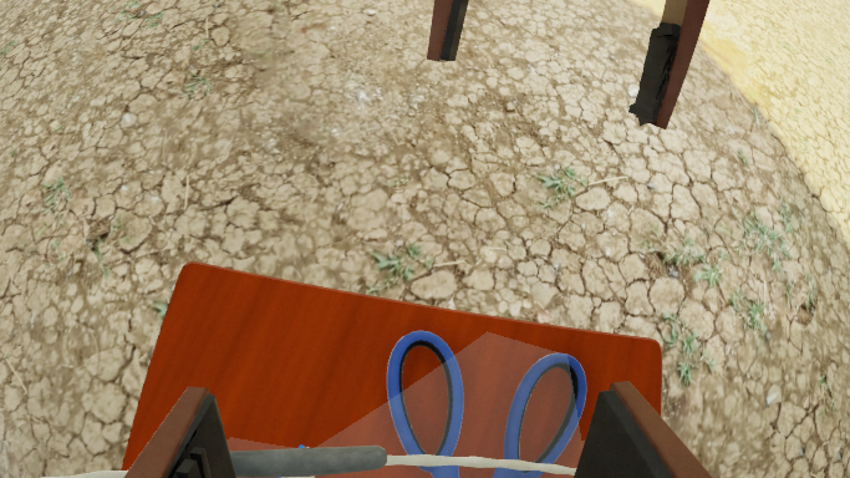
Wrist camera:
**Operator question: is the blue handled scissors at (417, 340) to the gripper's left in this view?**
No.

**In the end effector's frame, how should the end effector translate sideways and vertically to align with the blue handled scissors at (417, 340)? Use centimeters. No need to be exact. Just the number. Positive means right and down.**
(1, 4)

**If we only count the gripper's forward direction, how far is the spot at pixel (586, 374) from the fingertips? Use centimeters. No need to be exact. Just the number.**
11

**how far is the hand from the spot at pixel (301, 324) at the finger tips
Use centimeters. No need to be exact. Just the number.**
14

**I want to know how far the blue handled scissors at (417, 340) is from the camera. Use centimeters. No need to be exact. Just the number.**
21

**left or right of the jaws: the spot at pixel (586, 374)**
right

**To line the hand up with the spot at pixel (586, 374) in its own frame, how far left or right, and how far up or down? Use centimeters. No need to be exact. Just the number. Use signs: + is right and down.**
(9, 6)

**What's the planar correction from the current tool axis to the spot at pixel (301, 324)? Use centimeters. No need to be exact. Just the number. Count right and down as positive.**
(-4, 4)

